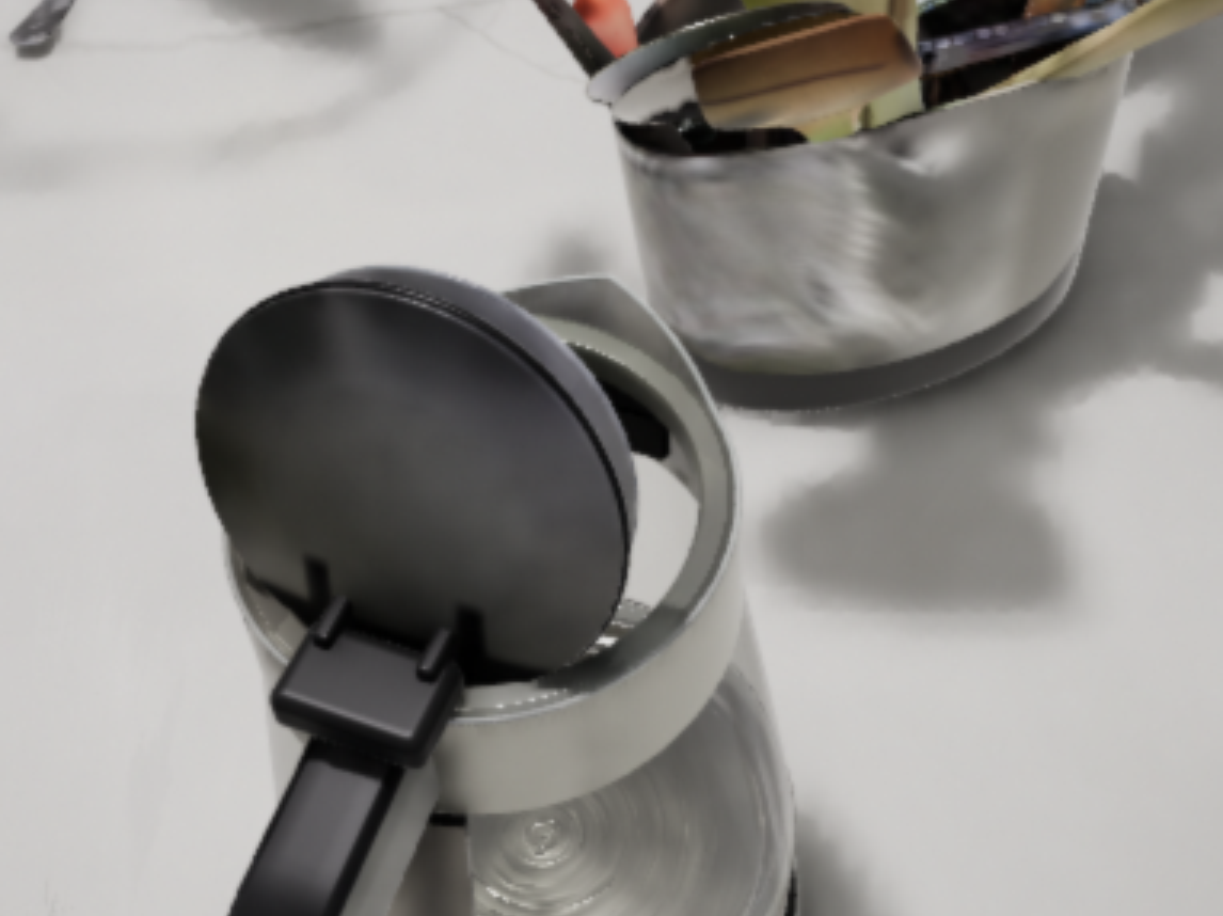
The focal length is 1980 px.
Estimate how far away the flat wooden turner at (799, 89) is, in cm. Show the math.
Real span ≈ 6.5 cm
Edge pixels: (704, 116), (918, 57)
Span in the image = √((918 - 704)² + (116 - 57)²) = 222 px
Distance from the camera = focal length · real span / span in the image = 1980 · 6.5 / 222 = 58.0 cm
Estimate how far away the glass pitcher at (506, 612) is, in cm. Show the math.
Real span ≈ 12.2 cm
Edge pixels: (243, 622), (749, 603)
Span in the image = √((749 - 243)² + (622 - 603)²) = 506 px
Distance from the camera = focal length · real span / span in the image = 1980 · 12.2 / 506 = 47.7 cm
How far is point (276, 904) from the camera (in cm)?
42.7
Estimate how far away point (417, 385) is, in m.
0.411
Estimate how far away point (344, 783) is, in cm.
44.0
